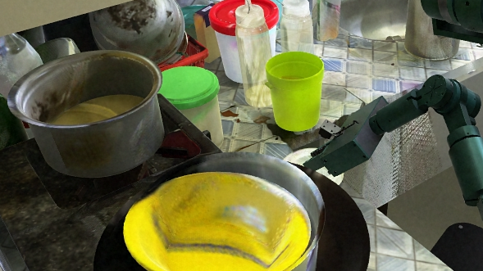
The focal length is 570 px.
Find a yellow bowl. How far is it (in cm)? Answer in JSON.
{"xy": [225, 219], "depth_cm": 68.7}
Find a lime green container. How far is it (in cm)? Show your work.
Location: (303, 93)
Opposite edges: (292, 130), (295, 51)
Size in the image = sqrt((295 - 292)^2 + (130 - 51)^2) = 79 px
Real size ≈ 17.3 cm
Depth = focal length * real size / size in the image = 570 * 17.3 / 79 = 124.8 cm
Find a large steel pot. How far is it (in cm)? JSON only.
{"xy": [77, 121], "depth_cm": 89.0}
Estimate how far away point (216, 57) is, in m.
1.48
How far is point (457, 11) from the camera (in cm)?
62.8
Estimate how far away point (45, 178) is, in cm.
95.0
